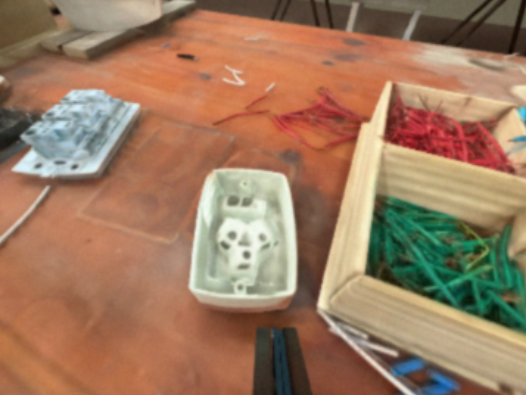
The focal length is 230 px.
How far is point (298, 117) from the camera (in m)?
0.256
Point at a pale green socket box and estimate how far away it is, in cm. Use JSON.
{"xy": [245, 230], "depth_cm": 13.6}
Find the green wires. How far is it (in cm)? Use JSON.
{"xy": [402, 268], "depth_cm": 13.1}
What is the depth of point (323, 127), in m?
0.242
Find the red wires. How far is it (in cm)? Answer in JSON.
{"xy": [464, 148], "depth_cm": 15.1}
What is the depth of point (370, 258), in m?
0.141
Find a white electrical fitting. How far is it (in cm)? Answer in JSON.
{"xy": [72, 131], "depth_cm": 19.5}
